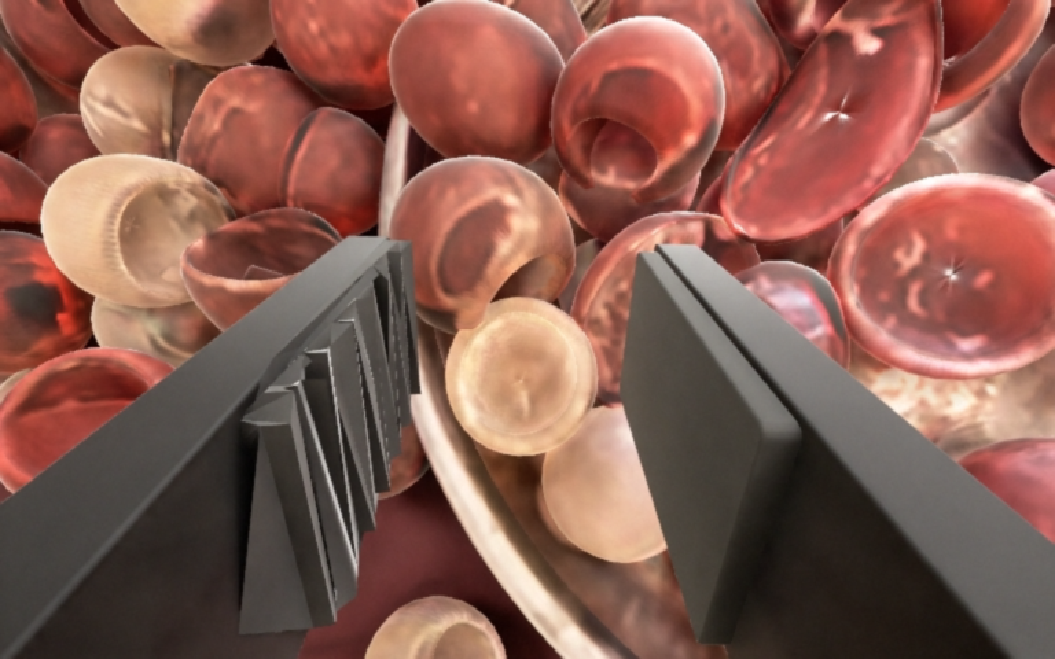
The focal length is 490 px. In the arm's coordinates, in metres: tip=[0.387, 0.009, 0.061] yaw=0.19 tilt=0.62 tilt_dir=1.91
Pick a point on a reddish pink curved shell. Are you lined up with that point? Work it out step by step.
Reddish pink curved shell: pixel (875, 122)
Spot straight below the gripper: (531, 341)
Offset right in the picture ≈ 0.071 m
Offset up in the picture ≈ 0.044 m
Picture right, in the arm's axes = (cos(yaw), sin(yaw)) = (cos(0.19), sin(0.19)) = (0.982, 0.189)
Picture up, in the arm's axes = (-sin(yaw), cos(yaw)) = (-0.189, 0.982)
Move = offset right × picture right + offset up × picture up = 0.071 × (0.982, 0.189) + 0.044 × (-0.189, 0.982) = (0.061, 0.057) m
Target = tip + move = (0.387, 0.009) + (0.061, 0.057) = (0.448, 0.066) m
Distance to move = √(0.061² + 0.057²) = 0.083 m
Lined up (within 0.02 m)? 0.083 ≥ 0.02, so no
